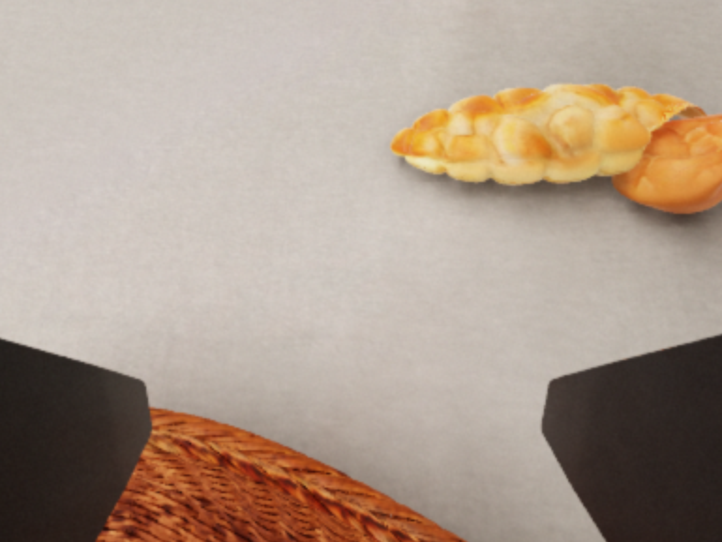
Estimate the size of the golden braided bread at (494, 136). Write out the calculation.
Actual size ≈ 16.2 cm
Opposite edges: (392, 140), (656, 130)
Size in pixels = √((656 - 392)² + (140 - 130)²) = 264 px
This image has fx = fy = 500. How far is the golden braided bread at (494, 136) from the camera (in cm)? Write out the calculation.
Distance from the camera = focal length × actual size / size in pixels = 500 × 16.2 / 264 = 30.7 cm
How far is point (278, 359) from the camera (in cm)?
27.7
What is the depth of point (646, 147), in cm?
31.5
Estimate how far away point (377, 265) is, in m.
0.304
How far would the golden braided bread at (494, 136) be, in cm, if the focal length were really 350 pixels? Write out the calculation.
Distance from the camera = focal length × actual size / size in pixels = 350 × 16.2 / 264 = 21.5 cm
